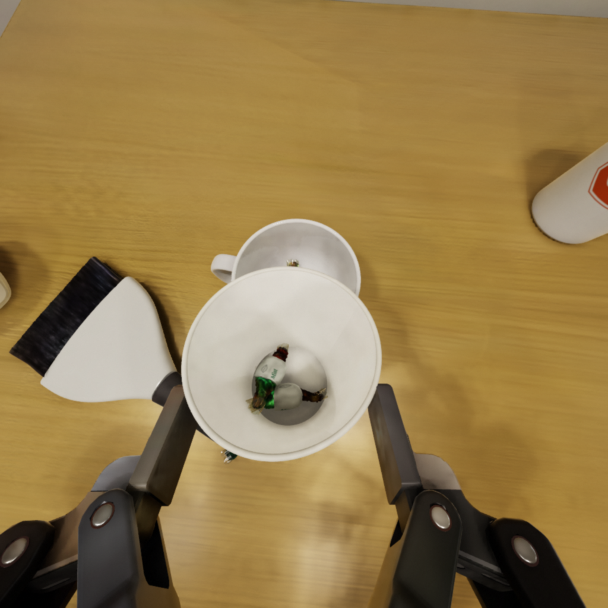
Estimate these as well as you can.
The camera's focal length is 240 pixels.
Which object, pixel <404, 38> or the white brush at <96, 347>, has more distance to the camera?
Pixel <404, 38>
Pixel <522, 290> is how far from the camera in inches? Round it.
12 in
delta depth pixel <35, 18> vs pixel <493, 415> in inches? Round it.
6 in
Estimate the distance that separates pixel <404, 38> and the white brush at <96, 347>. Give it in inches. Round it.
26 in
Depth to pixel <259, 319>, please. Give it in inches. Round it.
6 in
Do you think pixel <73, 162> or pixel <105, 274> is closer to the camera?
Pixel <105, 274>
In three-dimensional space, how far apart are pixel <259, 319> and pixel <493, 415> in inches? Round it.
12 in
